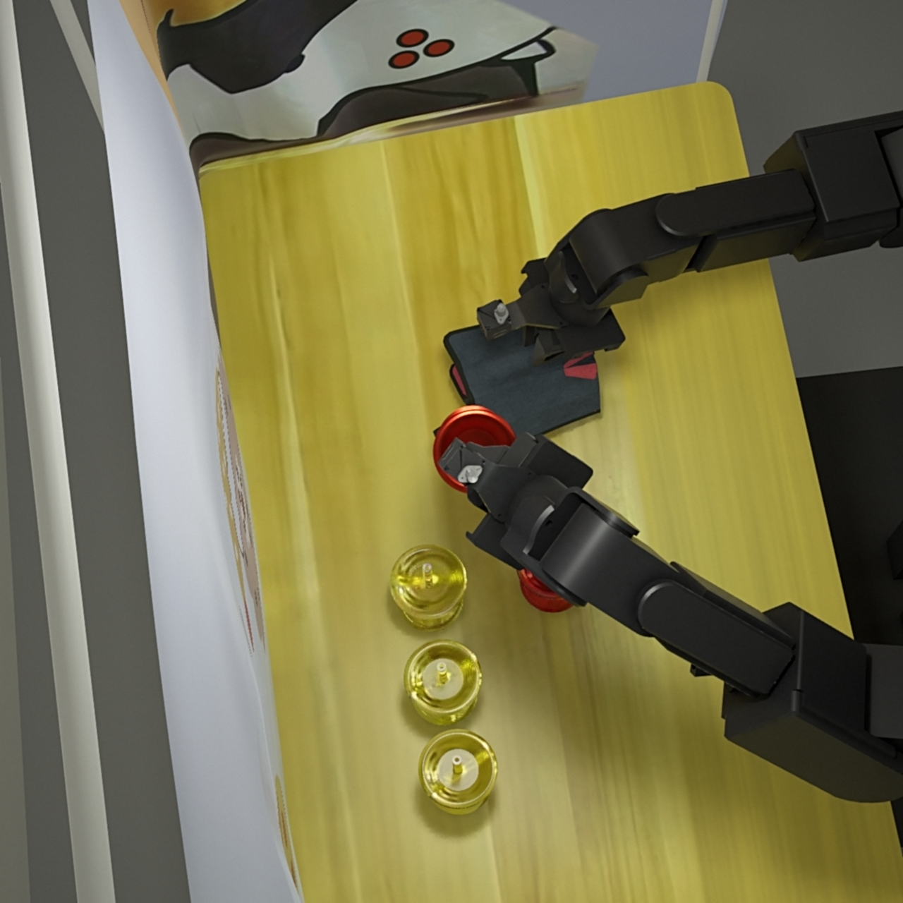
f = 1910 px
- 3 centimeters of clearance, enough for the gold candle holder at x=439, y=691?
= No
